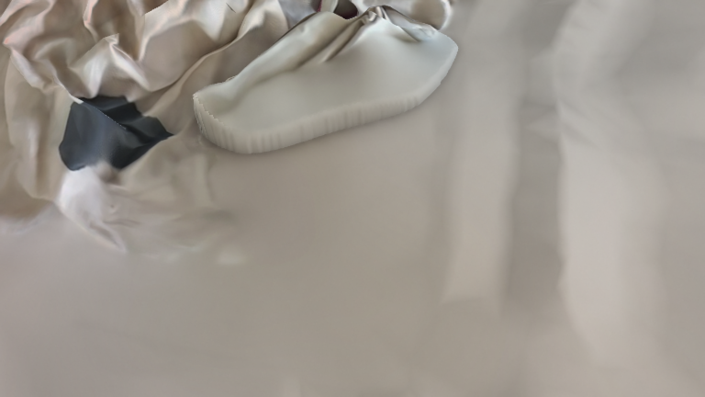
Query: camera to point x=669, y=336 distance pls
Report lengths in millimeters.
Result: around 866 mm
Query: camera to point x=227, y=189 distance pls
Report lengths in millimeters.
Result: around 948 mm
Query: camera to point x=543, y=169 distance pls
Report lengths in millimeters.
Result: around 931 mm
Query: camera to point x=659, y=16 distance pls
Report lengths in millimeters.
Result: around 1079 mm
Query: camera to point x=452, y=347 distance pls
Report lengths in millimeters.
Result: around 853 mm
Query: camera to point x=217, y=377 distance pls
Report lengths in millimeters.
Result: around 837 mm
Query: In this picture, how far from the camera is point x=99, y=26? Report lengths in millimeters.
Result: around 1040 mm
